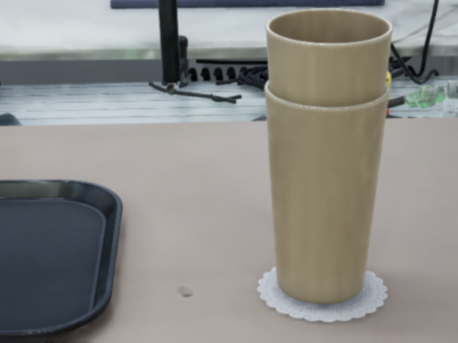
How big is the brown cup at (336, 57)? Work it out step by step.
Actual size ~ 8.3 cm
Endpoints: (267, 57), (388, 57)
Size in the image = 388 - 267 = 121 px
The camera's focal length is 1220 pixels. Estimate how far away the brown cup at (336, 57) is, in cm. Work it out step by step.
Depth = focal length * actual size / size in the image = 1220 * 8.3 / 121 = 83.7 cm
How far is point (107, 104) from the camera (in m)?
1.731
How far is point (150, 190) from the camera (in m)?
1.107
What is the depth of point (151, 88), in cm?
178.3
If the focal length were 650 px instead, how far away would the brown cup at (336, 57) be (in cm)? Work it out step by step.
Depth = focal length * actual size / size in the image = 650 * 8.3 / 121 = 44.6 cm
